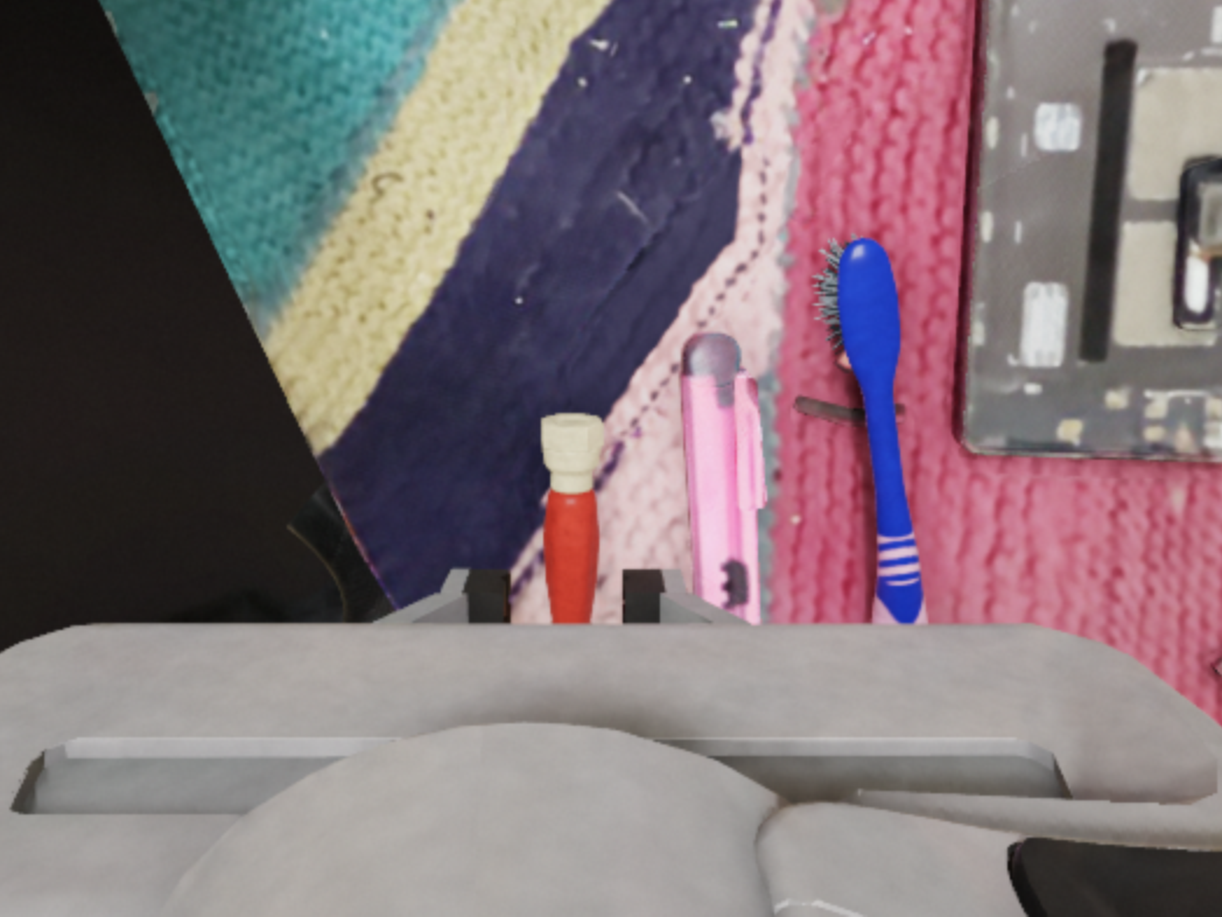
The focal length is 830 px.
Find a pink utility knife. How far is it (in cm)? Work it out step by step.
Position in the image: (714, 451)
Opposite edges: (688, 498), (764, 493)
Span in pixels = sqrt((764 - 688)^2 + (498 - 493)^2) = 76 px
Actual span ≈ 1.9 cm
Depth = focal length * actual span / span in pixels = 830 * 1.9 / 76 = 20.8 cm
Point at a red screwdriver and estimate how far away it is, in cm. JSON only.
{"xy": [579, 500], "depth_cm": 20.3}
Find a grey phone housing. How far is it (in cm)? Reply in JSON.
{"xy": [1085, 85], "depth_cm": 19.4}
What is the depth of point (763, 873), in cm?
6.8
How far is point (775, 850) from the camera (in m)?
0.069
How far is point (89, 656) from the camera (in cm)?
14.4
